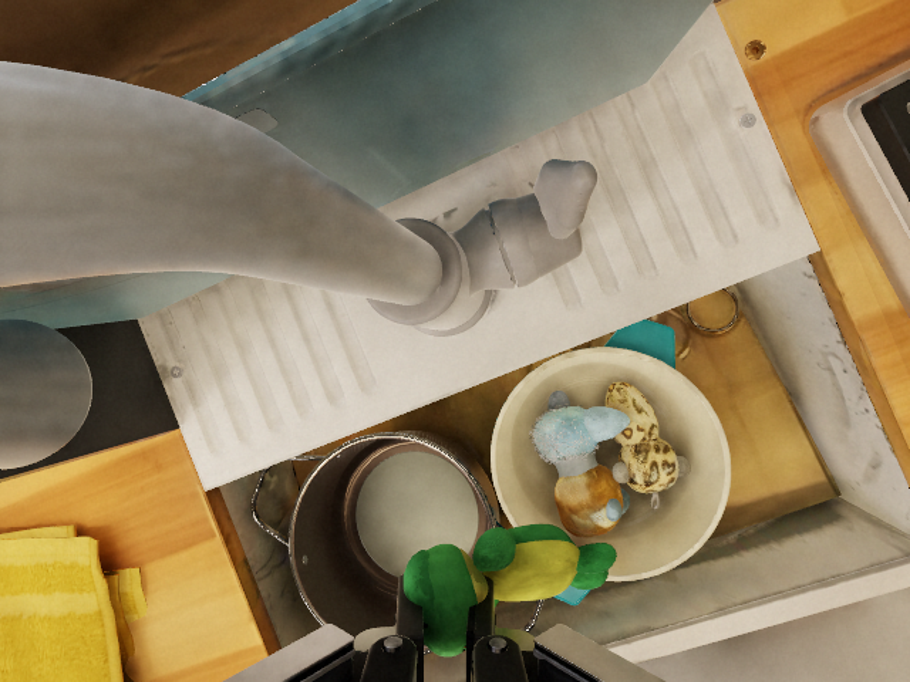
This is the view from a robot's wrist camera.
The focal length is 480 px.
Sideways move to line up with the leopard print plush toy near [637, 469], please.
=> right: 10.8 cm
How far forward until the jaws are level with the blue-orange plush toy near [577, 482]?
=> 11.7 cm
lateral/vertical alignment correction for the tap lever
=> right: 3.5 cm, up: 12.5 cm
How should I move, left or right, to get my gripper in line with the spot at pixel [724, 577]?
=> right
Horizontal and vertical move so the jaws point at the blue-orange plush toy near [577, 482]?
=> right: 7.4 cm, up: 0.6 cm
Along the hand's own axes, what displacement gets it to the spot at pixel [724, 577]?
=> right: 14.7 cm, down: 3.9 cm, forward: 9.6 cm
